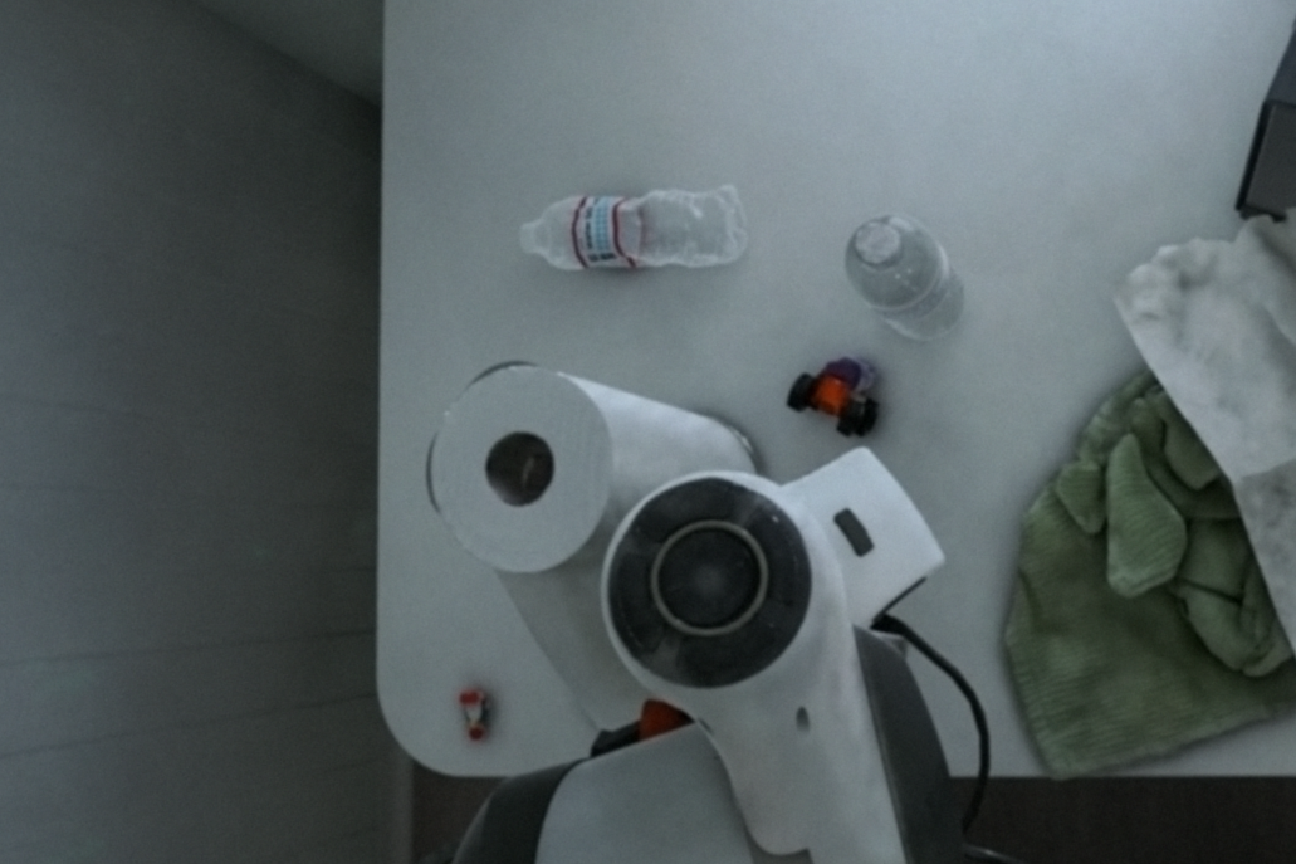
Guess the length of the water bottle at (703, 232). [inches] Around 7.3 in.
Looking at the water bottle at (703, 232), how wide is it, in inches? Around 2.1 in.
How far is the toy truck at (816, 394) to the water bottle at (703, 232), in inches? Around 6.1 in.
